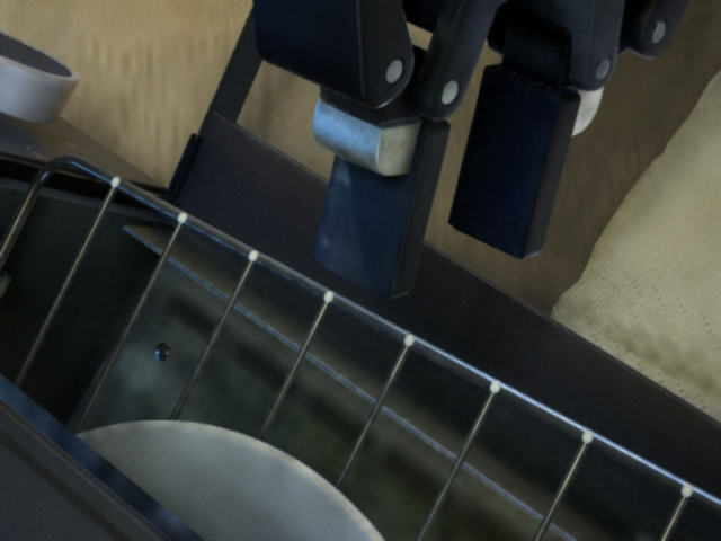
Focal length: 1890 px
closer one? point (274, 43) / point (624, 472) point (274, 43)
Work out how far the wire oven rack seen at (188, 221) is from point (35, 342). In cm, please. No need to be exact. roughly 5 cm
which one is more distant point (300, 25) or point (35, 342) point (35, 342)
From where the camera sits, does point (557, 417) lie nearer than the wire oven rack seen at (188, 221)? yep
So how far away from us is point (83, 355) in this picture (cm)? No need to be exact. roughly 53 cm
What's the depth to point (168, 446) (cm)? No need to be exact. roughly 41 cm
